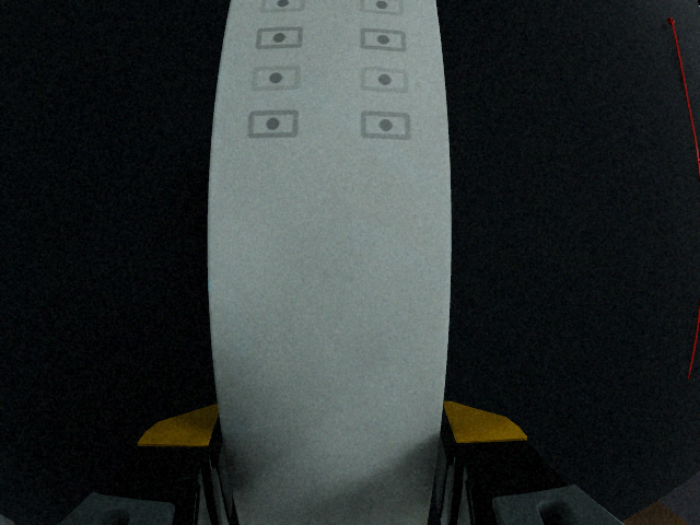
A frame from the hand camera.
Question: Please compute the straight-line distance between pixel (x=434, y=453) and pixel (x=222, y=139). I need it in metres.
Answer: 0.101 m

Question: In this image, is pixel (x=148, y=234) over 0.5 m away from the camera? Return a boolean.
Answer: false

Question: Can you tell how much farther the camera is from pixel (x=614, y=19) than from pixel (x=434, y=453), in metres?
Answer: 0.120 m

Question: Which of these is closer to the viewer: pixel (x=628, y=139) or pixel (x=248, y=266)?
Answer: pixel (x=248, y=266)

